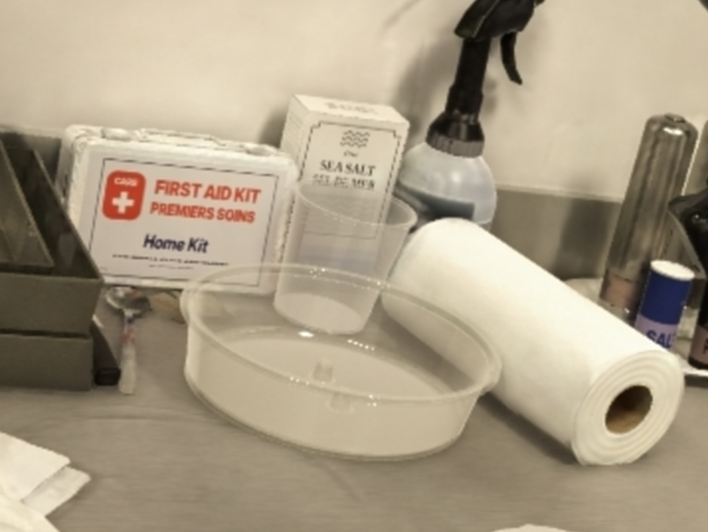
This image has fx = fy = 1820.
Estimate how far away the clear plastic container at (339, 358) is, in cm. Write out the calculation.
True size ≈ 22.5 cm
Edge pixels: (188, 330), (480, 395)
Size in the image = sqrt((480 - 188)^2 + (395 - 330)^2) = 299 px
Distance = focal length * true size / size in the image = 1820 * 22.5 / 299 = 137.0 cm
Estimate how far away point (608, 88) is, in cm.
179.2
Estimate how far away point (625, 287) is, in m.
1.71
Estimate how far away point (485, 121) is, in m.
1.76
